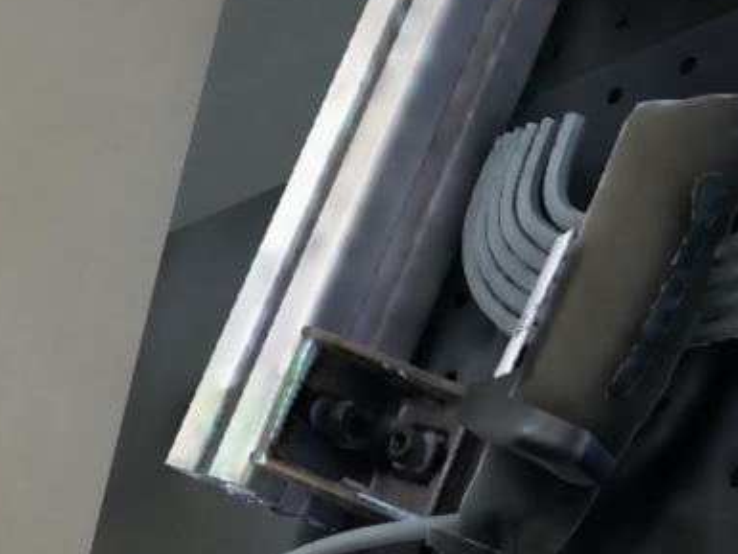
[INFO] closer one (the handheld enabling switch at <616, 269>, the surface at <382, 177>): The handheld enabling switch at <616, 269>.
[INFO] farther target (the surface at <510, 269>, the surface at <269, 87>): The surface at <269, 87>.
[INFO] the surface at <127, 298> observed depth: 1490 mm.
